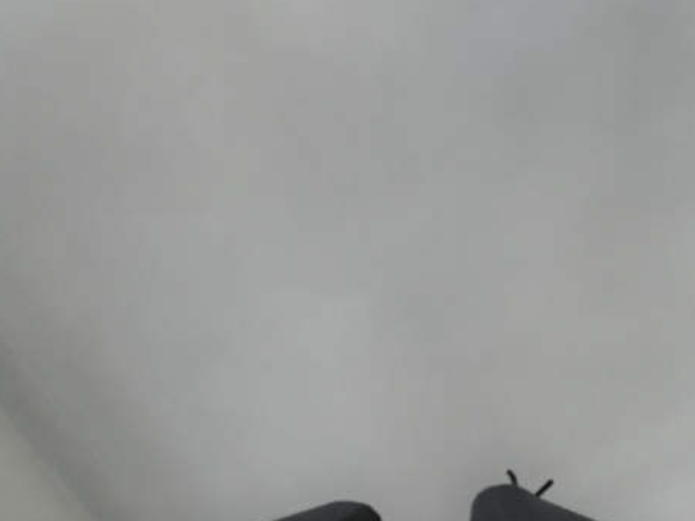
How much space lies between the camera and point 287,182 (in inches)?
4.94

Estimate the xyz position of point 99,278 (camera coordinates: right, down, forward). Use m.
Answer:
(-0.023, 0.002, 0.130)

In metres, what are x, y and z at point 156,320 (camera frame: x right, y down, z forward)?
(-0.018, 0.006, 0.131)

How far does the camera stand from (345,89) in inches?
4.81

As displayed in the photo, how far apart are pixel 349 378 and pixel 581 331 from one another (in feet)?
0.076

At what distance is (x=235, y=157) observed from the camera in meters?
0.125

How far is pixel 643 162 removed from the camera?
0.122 metres

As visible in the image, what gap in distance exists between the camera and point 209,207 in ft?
0.417

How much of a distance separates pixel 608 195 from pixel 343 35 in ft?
0.093

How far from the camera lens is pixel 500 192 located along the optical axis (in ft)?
0.408

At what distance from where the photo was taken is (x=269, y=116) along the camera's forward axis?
0.124 metres

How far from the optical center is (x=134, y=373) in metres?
0.133

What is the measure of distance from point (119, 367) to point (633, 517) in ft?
0.176

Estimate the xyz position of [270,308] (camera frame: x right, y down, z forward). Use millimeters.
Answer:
(-7, 5, 130)

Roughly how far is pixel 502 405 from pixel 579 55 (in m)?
0.035

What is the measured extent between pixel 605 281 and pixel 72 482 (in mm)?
57

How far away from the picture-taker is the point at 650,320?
12.7 centimetres
